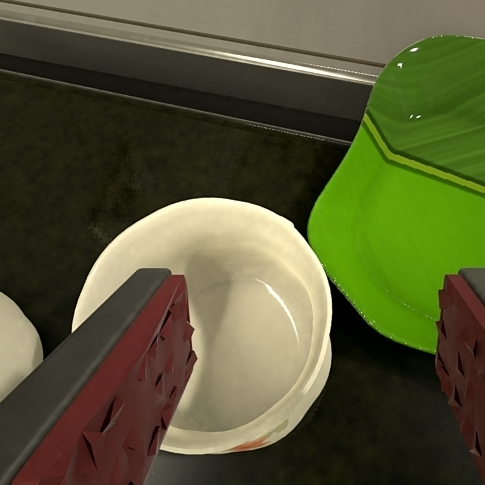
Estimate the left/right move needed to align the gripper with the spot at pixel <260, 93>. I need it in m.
0.032 to the left
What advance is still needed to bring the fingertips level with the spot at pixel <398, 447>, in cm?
6.7
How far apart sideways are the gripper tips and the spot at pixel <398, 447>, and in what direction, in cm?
3.0 to the right
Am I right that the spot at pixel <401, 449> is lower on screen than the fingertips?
yes
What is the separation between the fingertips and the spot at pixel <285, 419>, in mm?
72
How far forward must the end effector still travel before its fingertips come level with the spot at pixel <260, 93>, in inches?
8.6
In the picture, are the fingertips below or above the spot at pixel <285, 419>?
above
